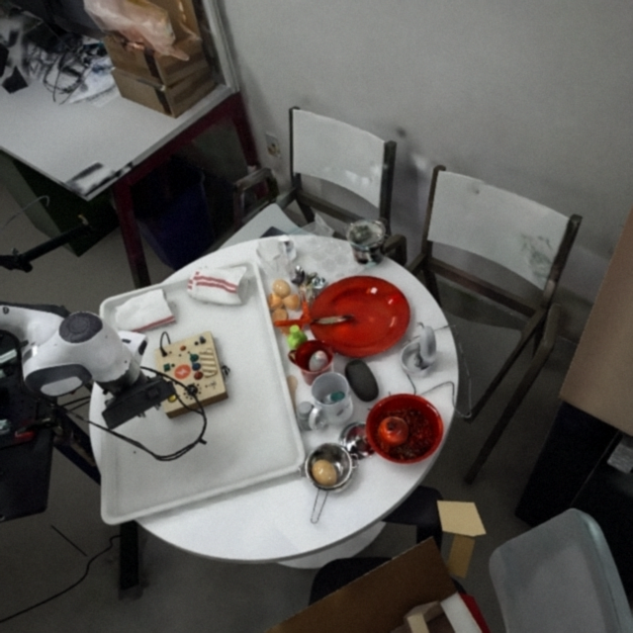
### Tell me the distance from the viewpoint to the chair at [471, 202]. Report lengths in meters. Reply in plain English.
The chair at [471, 202] has a depth from the camera of 1.71 metres.

### What is the distance between the camera and the dark red flakes at [418, 438] (meters)? Reply in plain English.
The depth at the dark red flakes at [418, 438] is 1.20 metres.

### Find the distance between the clear plastic packaging at [332, 267] and the camera. Report lengths in meters. Reply in plain English.
The camera is separated from the clear plastic packaging at [332, 267] by 1.55 metres.

### Report the point-to-point distance between the red plate at [353, 338] and the spot at [173, 143]. Report lengths in meters. Reply in plain English.
Straight-line distance, the red plate at [353, 338] to the spot at [173, 143]: 1.20 metres.

